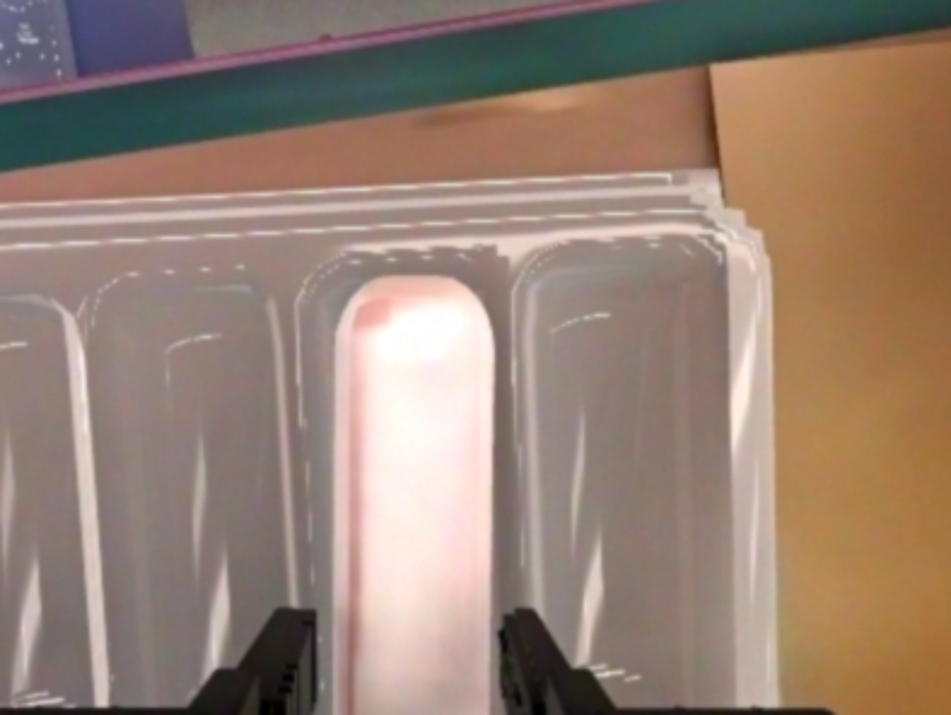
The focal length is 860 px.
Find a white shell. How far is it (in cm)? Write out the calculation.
Pixel: (392, 467)
Endpoints: (335, 504), (492, 506)
Size in the image = √((492 - 335)² + (506 - 504)²) = 157 px
Actual size ≈ 3.0 cm
Depth = focal length · actual size / size in the image = 860 · 3.0 / 157 = 16.4 cm
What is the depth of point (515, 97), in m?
0.193
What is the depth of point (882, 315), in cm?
19.2
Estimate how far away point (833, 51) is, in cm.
19.2
